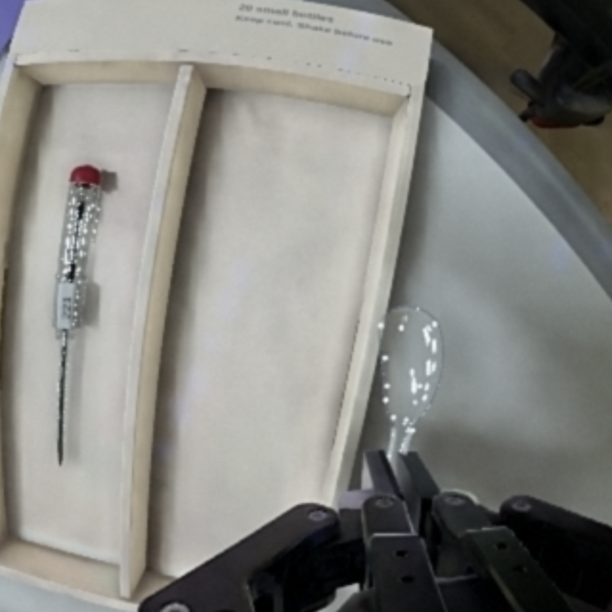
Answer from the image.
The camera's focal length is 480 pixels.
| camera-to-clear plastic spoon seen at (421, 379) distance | 6.2in |
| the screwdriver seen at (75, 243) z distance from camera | 7.5in |
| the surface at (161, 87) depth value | 8.0in |
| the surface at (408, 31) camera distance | 7.1in |
